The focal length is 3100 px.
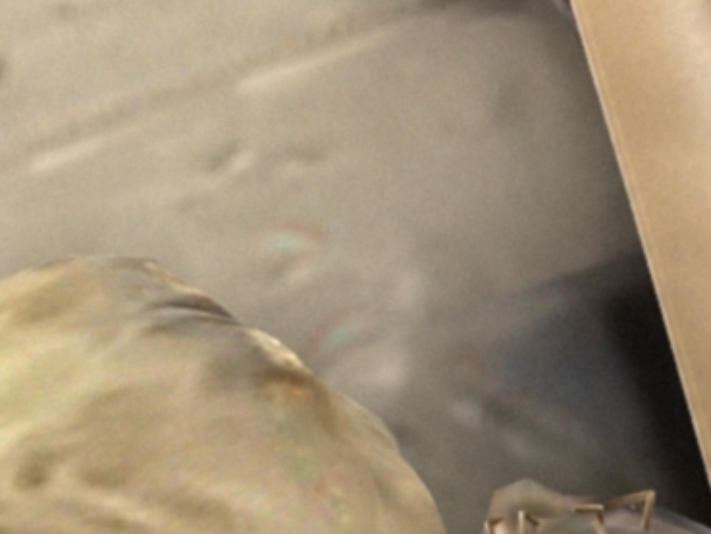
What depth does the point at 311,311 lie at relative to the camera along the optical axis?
32.6 cm

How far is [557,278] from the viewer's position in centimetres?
32.1

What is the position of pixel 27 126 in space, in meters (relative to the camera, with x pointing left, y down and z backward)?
(0.037, -0.016, -0.352)

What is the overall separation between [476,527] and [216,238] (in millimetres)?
49

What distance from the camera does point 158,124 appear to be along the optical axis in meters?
0.347

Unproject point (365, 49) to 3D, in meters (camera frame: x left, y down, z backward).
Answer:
(-0.001, -0.024, -0.346)

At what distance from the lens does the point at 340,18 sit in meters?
0.350

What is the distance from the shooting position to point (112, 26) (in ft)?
1.173

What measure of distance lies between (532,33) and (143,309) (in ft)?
0.225

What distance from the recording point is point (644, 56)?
0.310 metres

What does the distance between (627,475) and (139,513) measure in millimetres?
60

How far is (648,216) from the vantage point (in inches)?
11.72

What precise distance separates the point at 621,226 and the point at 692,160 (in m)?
0.024

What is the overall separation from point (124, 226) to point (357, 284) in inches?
1.15

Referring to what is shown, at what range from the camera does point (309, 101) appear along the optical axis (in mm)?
344

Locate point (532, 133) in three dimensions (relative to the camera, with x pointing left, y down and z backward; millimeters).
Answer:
(-19, -14, -333)

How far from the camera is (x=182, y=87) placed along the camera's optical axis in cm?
34.9
